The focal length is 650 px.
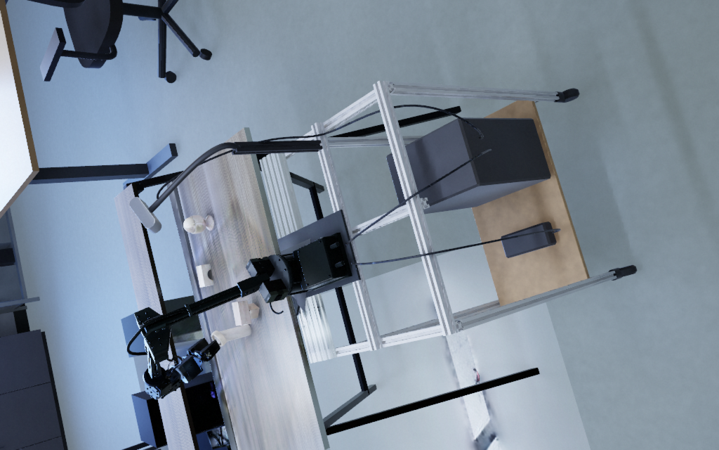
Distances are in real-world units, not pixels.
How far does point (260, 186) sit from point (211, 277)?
0.362 m

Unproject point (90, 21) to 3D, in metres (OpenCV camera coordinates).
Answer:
(-1.169, -0.885, 2.848)

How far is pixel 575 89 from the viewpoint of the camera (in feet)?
5.600

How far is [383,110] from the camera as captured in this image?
1269mm

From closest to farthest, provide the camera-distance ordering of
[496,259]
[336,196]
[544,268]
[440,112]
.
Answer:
1. [336,196]
2. [544,268]
3. [496,259]
4. [440,112]

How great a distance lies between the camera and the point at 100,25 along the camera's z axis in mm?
2782

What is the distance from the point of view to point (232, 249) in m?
1.730

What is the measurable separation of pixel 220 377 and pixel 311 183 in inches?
32.68

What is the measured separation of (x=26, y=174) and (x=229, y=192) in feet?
5.509

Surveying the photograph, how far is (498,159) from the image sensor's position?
1.498m

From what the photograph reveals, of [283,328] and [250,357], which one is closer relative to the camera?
[283,328]

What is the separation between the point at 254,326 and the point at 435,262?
0.651 m

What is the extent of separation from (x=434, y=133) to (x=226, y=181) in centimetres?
57.0

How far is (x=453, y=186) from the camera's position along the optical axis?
1477mm

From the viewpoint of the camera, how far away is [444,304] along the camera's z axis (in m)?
1.206

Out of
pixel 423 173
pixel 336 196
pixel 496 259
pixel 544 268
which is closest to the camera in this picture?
pixel 336 196

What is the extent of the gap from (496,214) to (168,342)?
3.008 feet

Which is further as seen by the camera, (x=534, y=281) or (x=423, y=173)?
(x=534, y=281)

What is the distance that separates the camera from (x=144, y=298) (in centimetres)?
185.8

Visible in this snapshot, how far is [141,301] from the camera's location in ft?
6.149

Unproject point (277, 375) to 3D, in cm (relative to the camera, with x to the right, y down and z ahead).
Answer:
(-20.4, 37.6, 163.3)

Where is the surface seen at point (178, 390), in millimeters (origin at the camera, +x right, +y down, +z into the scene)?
(-485, 444, 1757)

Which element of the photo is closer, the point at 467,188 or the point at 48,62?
the point at 467,188
